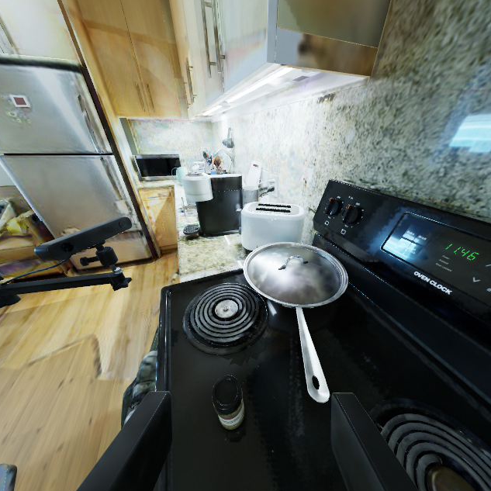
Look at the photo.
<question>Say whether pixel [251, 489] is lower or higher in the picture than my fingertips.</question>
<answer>lower</answer>
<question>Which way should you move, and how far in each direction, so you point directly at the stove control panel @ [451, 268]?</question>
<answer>364 millimeters right, then 24 millimeters up</answer>
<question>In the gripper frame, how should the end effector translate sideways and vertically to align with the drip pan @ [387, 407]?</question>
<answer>241 millimeters right, then 226 millimeters down</answer>
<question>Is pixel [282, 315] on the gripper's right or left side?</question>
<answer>right</answer>
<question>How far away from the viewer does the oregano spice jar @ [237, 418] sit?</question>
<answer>280 millimeters</answer>
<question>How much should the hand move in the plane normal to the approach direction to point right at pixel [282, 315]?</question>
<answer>77 millimeters right, then 121 millimeters down</answer>
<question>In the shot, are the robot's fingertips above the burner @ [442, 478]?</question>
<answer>yes</answer>
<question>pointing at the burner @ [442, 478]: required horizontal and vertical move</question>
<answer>264 millimeters right, then 261 millimeters down</answer>
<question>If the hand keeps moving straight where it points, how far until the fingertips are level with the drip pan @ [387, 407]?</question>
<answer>241 millimeters</answer>
